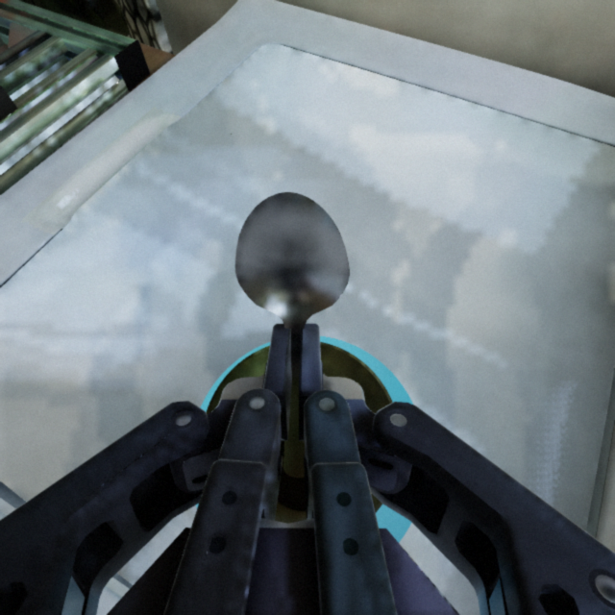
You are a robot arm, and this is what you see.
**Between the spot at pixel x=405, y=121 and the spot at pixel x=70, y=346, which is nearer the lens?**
the spot at pixel x=70, y=346

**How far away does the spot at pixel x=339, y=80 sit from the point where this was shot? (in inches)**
approximately 17.0 inches

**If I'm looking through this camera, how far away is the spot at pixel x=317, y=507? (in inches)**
approximately 2.9 inches

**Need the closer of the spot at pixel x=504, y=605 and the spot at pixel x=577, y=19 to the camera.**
the spot at pixel x=504, y=605

